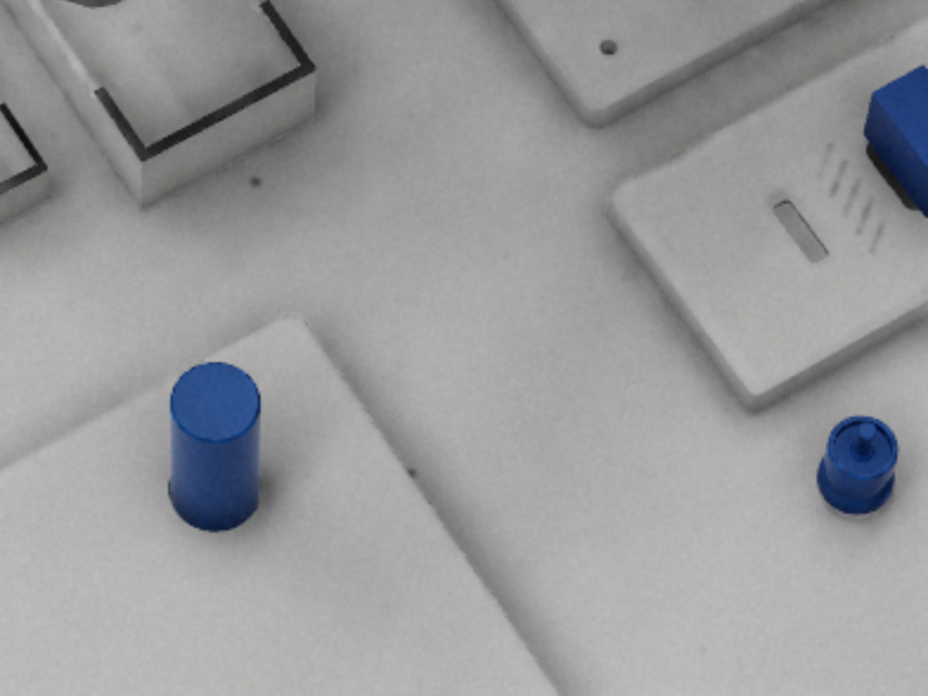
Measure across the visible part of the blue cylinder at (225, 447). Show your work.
Real size ≈ 1.6 cm
Edge pixels: (170, 447), (259, 447)
Size in the image = 259 - 170 = 89 px
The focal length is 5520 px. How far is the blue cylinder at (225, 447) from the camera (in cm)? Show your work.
Depth = focal length * real size / size in the image = 5520 * 1.6 / 89 = 99.2 cm
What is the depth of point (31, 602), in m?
0.998
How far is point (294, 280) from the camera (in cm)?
104.4
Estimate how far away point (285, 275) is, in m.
1.044
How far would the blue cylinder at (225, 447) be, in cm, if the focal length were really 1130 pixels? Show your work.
Depth = focal length * real size / size in the image = 1130 * 1.6 / 89 = 20.3 cm
